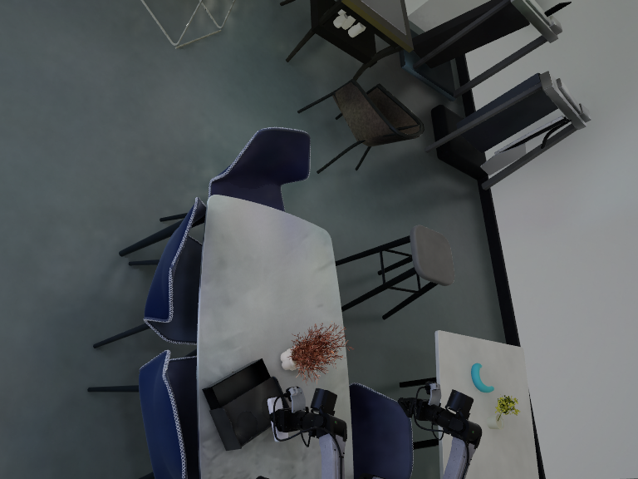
How far back from the lens is the dark grey drawer box located at (242, 399)? Give it in meters. Just the number. 1.80
How far back from the lens is pixel (318, 338)? Give it in meters. Just the number. 2.03
How far back from the lens is the blue chair located at (169, 312)? Give it in meters. Just the number. 1.88
How far back from the lens is the reddish-brown artificial plant located at (315, 349)? Give it in meters. Just the number. 2.02
How far back from the lens is pixel (254, 228)? Give it in meters. Just the number. 2.19
